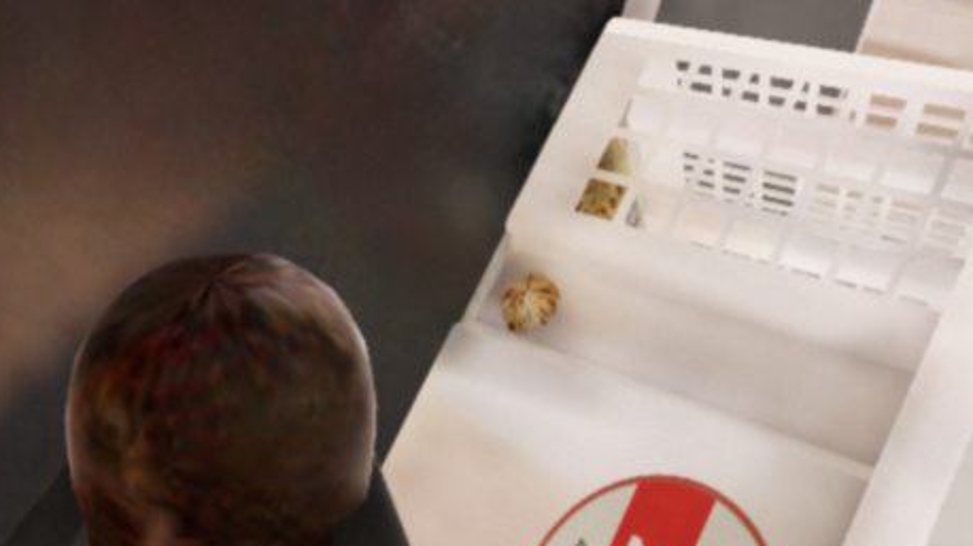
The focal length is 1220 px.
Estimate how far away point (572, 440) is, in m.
0.400
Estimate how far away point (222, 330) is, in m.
0.098
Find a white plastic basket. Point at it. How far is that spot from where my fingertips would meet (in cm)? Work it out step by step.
Where the fingertips would meet: at (230, 470), depth ≈ 12.7 cm
White plastic basket: at (585, 491), depth ≈ 39.1 cm
Ahead = object depth − fingertip depth = 39.1 − 12.7 = 26.4 cm
Right of the fingertips ≈ 8.9 cm
Down from the fingertips ≈ 6.1 cm
Total distance = √(ahead² + right² + down²) = √(26.4² + 8.9² + 6.1²) = 28.5 cm
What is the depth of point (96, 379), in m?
0.099
